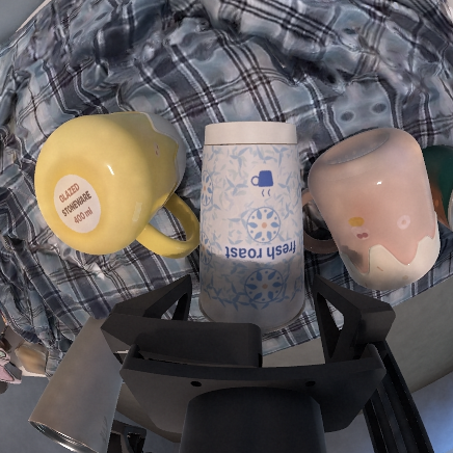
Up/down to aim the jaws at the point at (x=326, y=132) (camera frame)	up
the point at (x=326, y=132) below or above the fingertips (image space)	above
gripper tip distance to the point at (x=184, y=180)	10.0 cm
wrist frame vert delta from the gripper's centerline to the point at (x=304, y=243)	up: 0.9 cm
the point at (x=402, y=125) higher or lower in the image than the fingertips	higher
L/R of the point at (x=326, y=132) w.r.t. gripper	right
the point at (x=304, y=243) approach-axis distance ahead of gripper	4.4 cm
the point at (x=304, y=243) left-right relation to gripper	right
